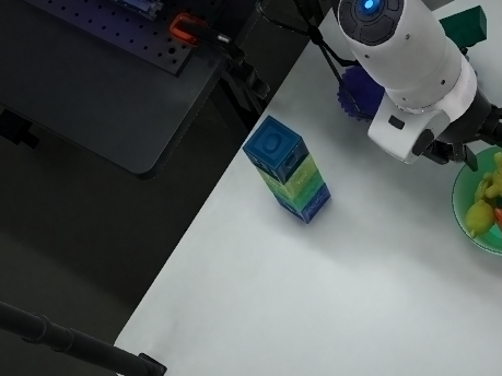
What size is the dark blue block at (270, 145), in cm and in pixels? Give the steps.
Real size: about 7.3 cm
Edges: (254, 132), (298, 167)
Size in pixels = sqrt((298 - 254)^2 + (167 - 132)^2) = 56 px
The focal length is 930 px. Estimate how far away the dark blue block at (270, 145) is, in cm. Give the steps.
Distance = focal length * real size / size in pixels = 930 * 7.3 / 56 = 121.2 cm
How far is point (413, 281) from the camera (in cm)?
126.8
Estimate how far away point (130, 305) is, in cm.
212.6
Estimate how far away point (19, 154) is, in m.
2.294
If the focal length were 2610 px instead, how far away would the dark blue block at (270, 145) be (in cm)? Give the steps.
Distance = focal length * real size / size in pixels = 2610 * 7.3 / 56 = 340.2 cm
